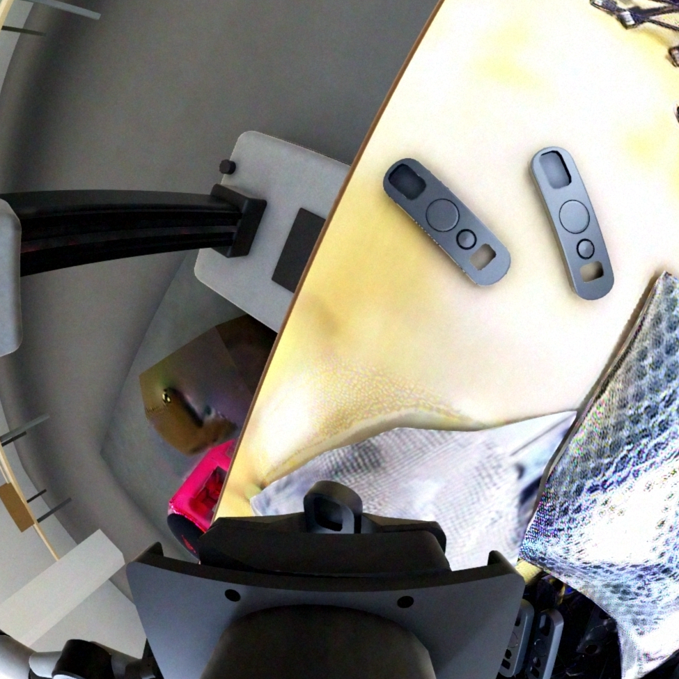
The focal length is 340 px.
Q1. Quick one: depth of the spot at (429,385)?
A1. ~217 mm.

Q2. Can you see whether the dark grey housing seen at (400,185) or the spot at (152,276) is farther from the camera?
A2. The spot at (152,276).

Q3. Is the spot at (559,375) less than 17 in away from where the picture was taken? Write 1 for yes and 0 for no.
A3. 1

